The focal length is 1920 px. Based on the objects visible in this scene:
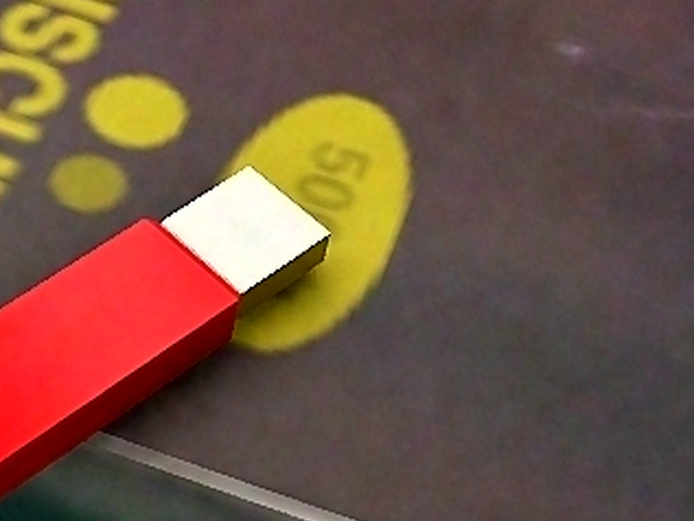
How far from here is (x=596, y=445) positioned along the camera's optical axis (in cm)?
19.1

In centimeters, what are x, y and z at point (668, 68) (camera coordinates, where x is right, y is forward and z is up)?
(3.7, 22.9, 2.2)

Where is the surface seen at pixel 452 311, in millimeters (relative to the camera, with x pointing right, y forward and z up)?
(11, 199, -5)

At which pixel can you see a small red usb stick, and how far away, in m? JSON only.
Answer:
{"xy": [176, 307], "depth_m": 0.185}

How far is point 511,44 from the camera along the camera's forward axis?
0.748 ft

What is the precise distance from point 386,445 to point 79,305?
3.2cm

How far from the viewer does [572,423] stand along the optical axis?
0.19 m

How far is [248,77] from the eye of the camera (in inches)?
8.56

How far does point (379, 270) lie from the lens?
0.660ft

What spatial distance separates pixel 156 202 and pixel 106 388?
0.03 m

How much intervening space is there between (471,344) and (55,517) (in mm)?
45

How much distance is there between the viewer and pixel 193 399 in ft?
0.61

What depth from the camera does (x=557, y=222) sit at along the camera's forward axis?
210mm

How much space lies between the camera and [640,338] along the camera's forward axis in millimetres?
201

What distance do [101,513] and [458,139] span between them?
0.06 metres
